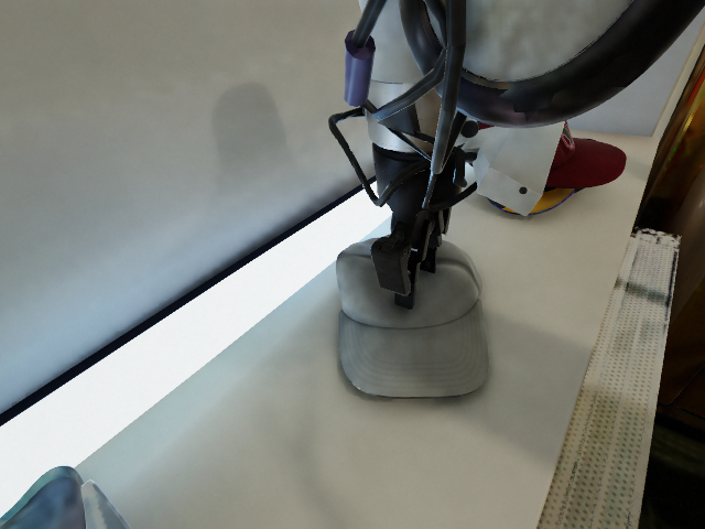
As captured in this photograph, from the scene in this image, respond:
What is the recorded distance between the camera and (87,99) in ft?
0.909

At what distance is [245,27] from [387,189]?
245mm

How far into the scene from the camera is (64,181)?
0.935ft

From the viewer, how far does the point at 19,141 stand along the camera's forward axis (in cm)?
25.8

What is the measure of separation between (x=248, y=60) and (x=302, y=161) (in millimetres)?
137

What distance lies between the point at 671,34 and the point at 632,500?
0.508 metres

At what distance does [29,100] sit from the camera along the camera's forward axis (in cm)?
25.4

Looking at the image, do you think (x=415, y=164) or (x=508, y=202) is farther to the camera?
(x=415, y=164)

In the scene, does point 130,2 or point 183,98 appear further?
point 183,98

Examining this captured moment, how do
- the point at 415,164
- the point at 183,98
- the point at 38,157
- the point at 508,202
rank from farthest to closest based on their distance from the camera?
the point at 183,98
the point at 38,157
the point at 415,164
the point at 508,202

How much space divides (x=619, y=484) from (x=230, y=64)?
0.651 metres

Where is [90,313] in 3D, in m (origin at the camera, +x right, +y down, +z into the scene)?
(-0.252, 0.047, 0.341)

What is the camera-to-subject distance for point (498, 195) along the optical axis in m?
0.212

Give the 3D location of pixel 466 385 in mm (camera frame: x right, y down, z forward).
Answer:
(111, 117, 322)

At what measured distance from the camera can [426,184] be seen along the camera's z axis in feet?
0.869

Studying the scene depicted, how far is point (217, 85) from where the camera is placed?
34.7 centimetres

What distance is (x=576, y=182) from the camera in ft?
1.668

